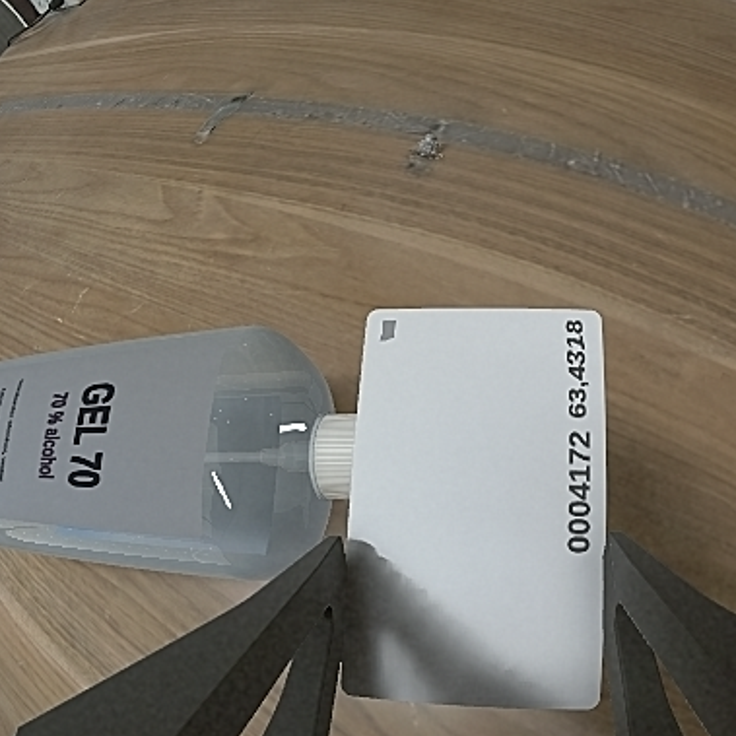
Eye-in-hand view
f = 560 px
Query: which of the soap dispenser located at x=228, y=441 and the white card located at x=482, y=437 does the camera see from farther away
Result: soap dispenser
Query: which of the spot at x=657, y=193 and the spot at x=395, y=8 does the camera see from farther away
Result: spot at x=395, y=8
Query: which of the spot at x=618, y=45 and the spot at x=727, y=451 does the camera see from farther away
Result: spot at x=618, y=45
